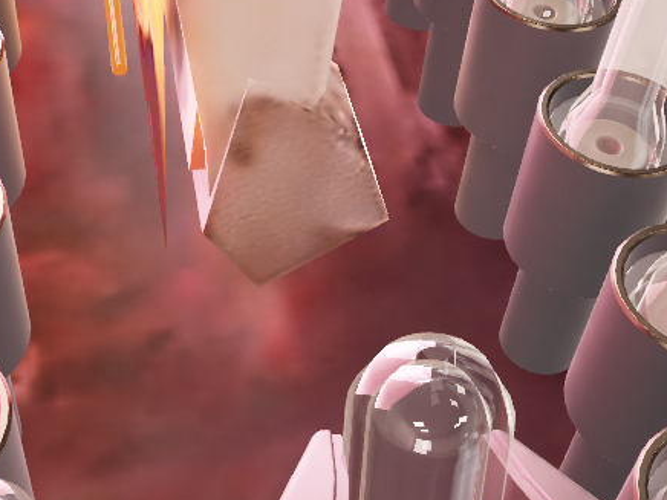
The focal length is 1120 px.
As far as I can tell, the spot at pixel (176, 234) is 362 millimetres from the camera.
The 3D distance between the spot at pixel (447, 259) and the spot at pixel (398, 188) comes to 34 millimetres.
Measured from the camera, the spot at pixel (465, 31) is 351 millimetres away.
The camera depth at the spot at pixel (422, 234) is 371 millimetres.
The camera is separated from the spot at pixel (562, 363) by 328 millimetres.
The straight-line distance between the spot at pixel (176, 234) and the spot at pixel (94, 326) is 44 millimetres.
The range from the camera to the spot at pixel (447, 259) is 365 millimetres.
The spot at pixel (94, 326) appears at a camera distance of 335 millimetres.
